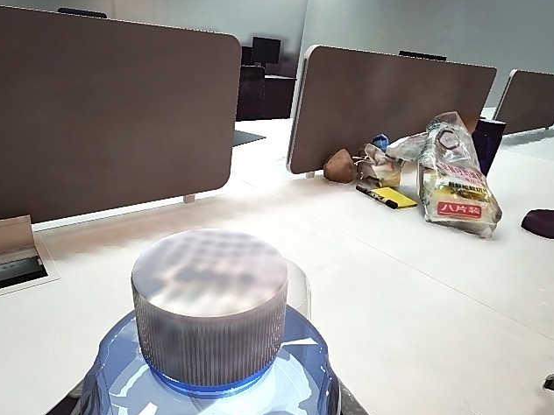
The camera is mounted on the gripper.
The straight-line distance between the dark purple pouch near (549, 223) and the brown rounded bag near (342, 172) is four hundred sixty-five millimetres.
Along the optical axis, the brown rounded bag near (342, 172) lies beyond the point at (441, 284) by three hundred ninety-eight millimetres.
Between the point at (500, 183) and the dark purple pouch near (549, 223), the nearer to the camera turns out to be the dark purple pouch near (549, 223).
Between the point at (298, 94) and the point at (196, 228), the one more in the foreground is the point at (196, 228).
The point at (196, 228) and the point at (500, 183) are one thousand thirty-three millimetres apart.
From the look of it, the point at (365, 268) is six hundred eighteen millimetres from the camera.
